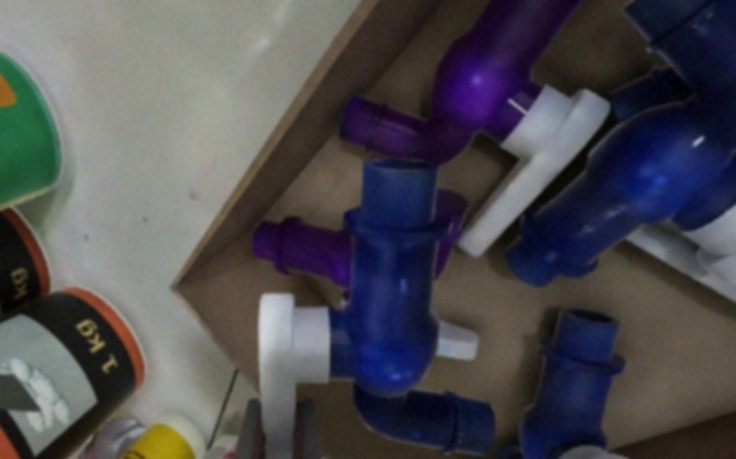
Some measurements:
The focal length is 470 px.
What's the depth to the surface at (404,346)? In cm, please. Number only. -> 12.0
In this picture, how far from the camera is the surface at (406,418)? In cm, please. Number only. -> 13.6
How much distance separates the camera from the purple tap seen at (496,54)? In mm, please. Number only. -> 144
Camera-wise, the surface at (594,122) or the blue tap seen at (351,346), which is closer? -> blue tap seen at (351,346)
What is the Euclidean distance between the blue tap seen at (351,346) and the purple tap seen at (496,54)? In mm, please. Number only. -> 92
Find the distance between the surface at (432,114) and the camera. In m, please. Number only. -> 0.162
